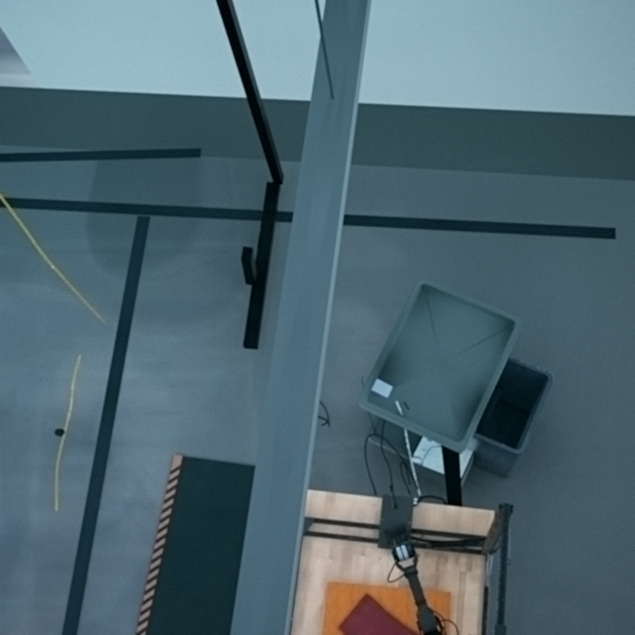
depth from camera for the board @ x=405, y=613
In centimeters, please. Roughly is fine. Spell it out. Three hundred sixty centimetres.
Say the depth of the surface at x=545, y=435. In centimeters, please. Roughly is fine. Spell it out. Four hundred sixty centimetres.
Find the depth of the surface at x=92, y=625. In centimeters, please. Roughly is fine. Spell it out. Four hundred fifty-two centimetres.
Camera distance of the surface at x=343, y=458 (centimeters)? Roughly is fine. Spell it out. Four hundred sixty-seven centimetres.
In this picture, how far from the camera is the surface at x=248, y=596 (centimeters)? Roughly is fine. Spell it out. One hundred seventy-seven centimetres.
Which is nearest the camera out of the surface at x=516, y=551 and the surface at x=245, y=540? The surface at x=245, y=540.
